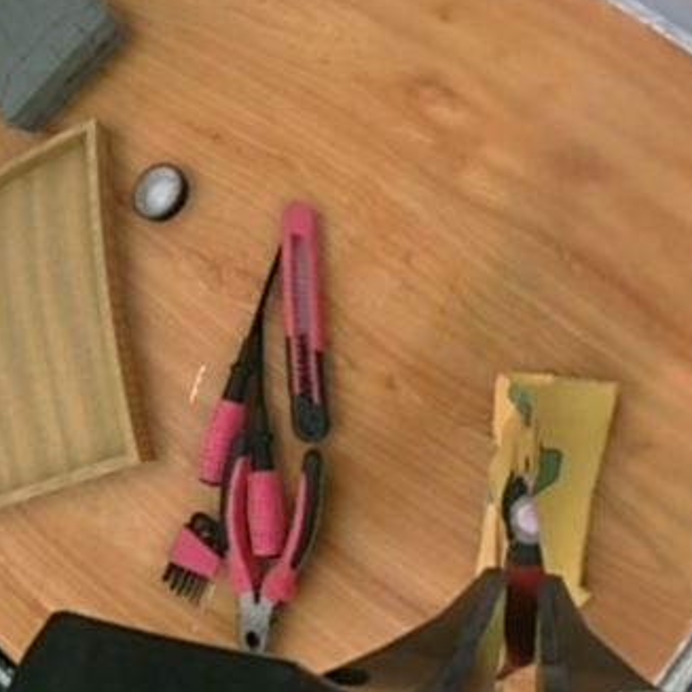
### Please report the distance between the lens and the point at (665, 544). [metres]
0.351 metres

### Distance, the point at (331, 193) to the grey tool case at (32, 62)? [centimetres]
28.3 centimetres

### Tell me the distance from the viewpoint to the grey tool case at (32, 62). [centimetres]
44.0 centimetres

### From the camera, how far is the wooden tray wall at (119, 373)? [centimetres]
41.3 centimetres

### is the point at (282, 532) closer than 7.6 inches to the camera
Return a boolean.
false

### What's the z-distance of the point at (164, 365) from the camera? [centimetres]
43.4 centimetres

